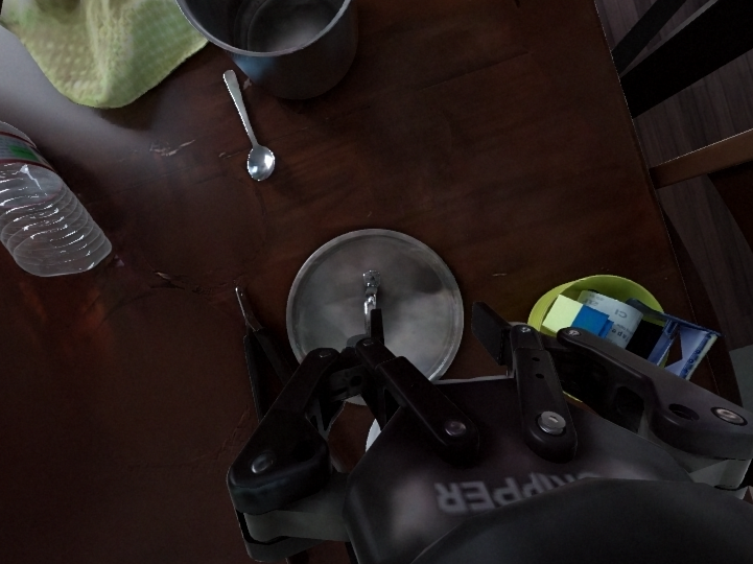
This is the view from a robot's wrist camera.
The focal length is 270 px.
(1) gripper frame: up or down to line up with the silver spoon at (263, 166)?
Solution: up
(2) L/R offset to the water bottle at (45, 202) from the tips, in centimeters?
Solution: left 34.0 centimeters
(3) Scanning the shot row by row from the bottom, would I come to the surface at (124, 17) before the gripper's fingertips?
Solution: no
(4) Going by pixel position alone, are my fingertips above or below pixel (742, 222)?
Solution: below
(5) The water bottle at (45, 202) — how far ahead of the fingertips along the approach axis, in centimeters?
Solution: 12.4 centimeters
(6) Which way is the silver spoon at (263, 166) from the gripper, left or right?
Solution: left
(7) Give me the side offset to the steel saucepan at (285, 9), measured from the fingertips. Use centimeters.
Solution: left 12.2 centimeters
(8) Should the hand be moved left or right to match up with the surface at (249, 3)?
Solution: left
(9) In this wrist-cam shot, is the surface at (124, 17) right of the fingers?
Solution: no
